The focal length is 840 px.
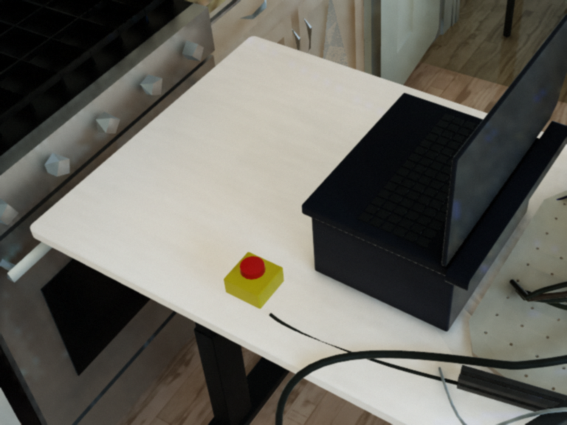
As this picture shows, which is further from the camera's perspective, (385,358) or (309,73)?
(309,73)

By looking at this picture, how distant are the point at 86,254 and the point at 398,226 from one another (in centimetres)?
54.9

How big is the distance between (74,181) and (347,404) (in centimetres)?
93.4

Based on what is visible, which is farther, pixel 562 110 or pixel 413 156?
pixel 562 110

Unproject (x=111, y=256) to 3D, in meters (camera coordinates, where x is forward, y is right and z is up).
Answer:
(1.430, -0.293, -0.075)

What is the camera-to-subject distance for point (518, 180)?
49.81 inches

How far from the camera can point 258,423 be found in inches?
84.17

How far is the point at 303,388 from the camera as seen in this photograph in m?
2.201

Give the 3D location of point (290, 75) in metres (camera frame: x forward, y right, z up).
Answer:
(1.758, 0.015, 0.286)

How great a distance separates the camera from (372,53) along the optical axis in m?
2.832

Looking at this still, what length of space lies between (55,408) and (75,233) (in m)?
0.588

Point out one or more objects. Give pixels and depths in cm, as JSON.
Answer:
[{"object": "laptop", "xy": [441, 175], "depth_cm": 128.8}]

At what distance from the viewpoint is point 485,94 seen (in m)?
3.024

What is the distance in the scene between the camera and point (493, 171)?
1186 millimetres

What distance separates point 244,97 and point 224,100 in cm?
4.0

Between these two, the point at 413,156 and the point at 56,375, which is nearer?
the point at 413,156

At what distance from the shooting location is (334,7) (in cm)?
246.2

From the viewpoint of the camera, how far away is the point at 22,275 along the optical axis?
1.638m
